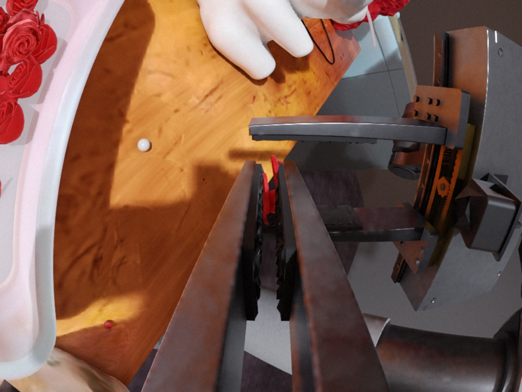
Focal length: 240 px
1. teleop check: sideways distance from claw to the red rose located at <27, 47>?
0.158 m to the left.
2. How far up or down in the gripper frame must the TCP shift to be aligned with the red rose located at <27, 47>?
0.090 m up.
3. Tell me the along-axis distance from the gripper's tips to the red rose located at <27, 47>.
0.029 m.
